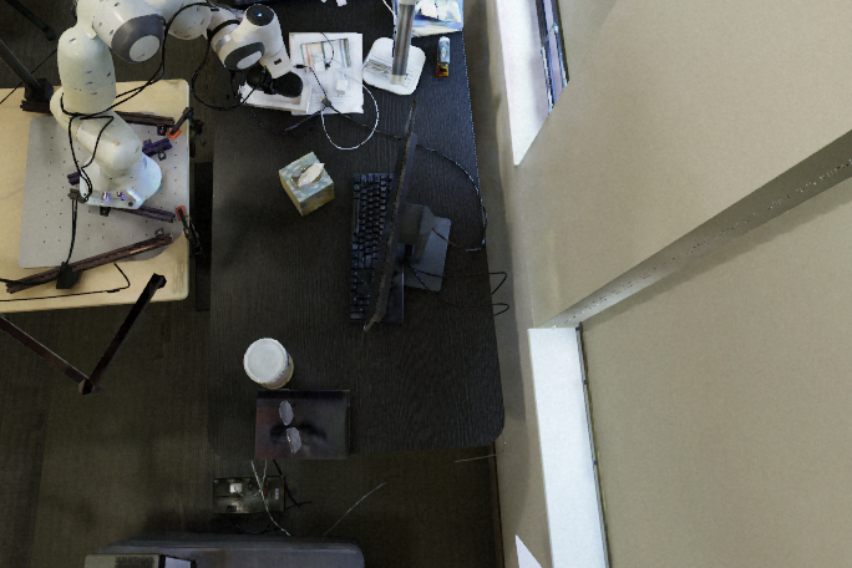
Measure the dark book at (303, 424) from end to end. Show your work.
Real size: about 24.3 cm
Opposite edges: (255, 424), (350, 424)
Size in pixels = 350 - 255 = 95 px
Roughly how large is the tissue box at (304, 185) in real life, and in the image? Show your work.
Real size: about 13.2 cm
Opposite edges: (288, 195), (326, 172)
Size in pixels = sqrt((326 - 288)^2 + (195 - 172)^2) = 44 px
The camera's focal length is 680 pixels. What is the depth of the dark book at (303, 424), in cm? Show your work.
Depth = focal length * real size / size in pixels = 680 * 24.3 / 95 = 173.9 cm
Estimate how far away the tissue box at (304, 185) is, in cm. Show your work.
Depth = focal length * real size / size in pixels = 680 * 13.2 / 44 = 204.0 cm
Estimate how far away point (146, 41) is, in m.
1.363
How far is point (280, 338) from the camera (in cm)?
188.4
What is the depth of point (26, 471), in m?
2.423
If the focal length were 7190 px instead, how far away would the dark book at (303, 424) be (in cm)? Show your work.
Depth = focal length * real size / size in pixels = 7190 * 24.3 / 95 = 1839.1 cm
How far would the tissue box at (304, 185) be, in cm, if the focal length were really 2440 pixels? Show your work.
Depth = focal length * real size / size in pixels = 2440 * 13.2 / 44 = 732.0 cm
